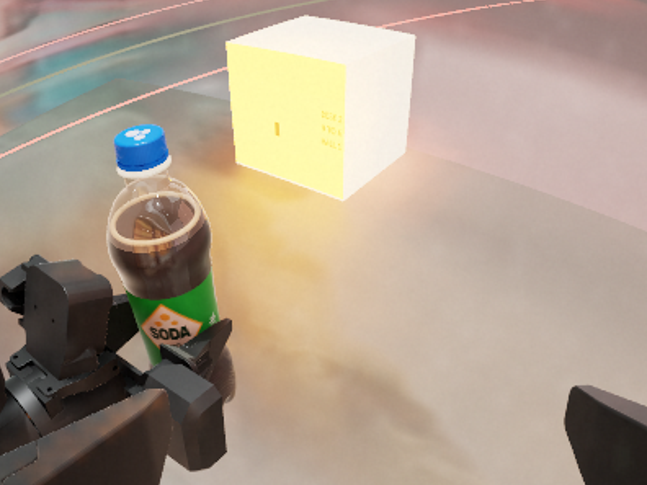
Comparing the spot at (280, 368) with the cola bottle seen at (162, 231), the object at greater depth is the spot at (280, 368).
The estimated distance from the spot at (397, 327) to the spot at (124, 449) is 5 feet.
The z-distance from the camera to the spot at (187, 413) is 1 foot.
Seen from the camera, the spot at (616, 306) lies at a depth of 6 feet.
